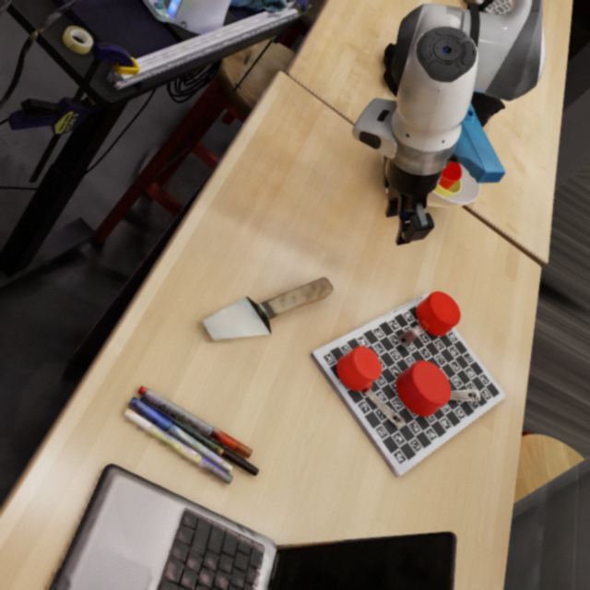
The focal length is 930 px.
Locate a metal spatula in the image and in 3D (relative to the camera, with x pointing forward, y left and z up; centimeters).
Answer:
(241,318), at (121.2, 6.9, -3.1)

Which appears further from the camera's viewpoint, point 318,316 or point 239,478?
point 318,316

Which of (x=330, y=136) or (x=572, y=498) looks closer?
(x=572, y=498)

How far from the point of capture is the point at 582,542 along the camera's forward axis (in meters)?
1.386

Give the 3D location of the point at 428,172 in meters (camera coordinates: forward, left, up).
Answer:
(1.183, -0.169, 0.155)

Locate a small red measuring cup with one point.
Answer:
(359, 364)

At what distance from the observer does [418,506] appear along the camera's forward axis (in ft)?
3.953

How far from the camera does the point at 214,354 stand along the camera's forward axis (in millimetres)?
1161

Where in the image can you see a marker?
[174,408]

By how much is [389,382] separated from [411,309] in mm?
163

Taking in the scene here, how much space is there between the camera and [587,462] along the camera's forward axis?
148.9cm

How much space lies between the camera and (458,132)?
1152mm

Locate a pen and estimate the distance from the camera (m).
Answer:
(223, 474), 1.052 m

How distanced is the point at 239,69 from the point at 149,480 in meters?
1.295

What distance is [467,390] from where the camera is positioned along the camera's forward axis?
4.487 ft

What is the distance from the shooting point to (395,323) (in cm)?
137.9

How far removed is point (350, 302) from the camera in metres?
1.361

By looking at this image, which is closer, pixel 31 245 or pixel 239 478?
pixel 239 478

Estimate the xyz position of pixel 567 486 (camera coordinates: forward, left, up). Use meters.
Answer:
(1.503, -0.439, -0.308)

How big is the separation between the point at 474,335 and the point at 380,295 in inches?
7.25

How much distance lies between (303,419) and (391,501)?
0.152 meters
